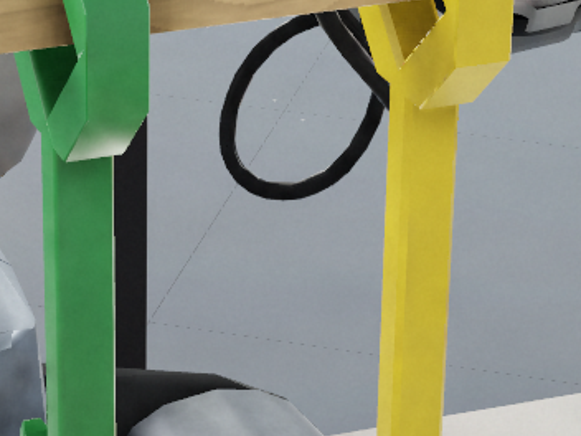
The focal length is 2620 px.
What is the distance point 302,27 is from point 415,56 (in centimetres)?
41.6

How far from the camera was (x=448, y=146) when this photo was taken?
39.0cm

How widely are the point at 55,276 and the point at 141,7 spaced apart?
0.049m

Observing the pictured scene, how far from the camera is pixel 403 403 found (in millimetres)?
406

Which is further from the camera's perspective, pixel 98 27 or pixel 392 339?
pixel 392 339

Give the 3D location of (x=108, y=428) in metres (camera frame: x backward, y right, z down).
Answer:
(-0.387, -0.027, 0.031)

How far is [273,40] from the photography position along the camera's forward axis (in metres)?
0.796

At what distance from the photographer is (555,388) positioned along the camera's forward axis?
2300 millimetres

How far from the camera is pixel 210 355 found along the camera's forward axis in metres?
2.336

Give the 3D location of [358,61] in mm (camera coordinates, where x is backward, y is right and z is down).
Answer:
(-666, 17, -40)

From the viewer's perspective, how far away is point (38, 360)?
78.5cm

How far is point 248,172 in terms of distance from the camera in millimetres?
801

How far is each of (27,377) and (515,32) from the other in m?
0.193

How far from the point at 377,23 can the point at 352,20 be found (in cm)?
27.7

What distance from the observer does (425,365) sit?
0.405 metres
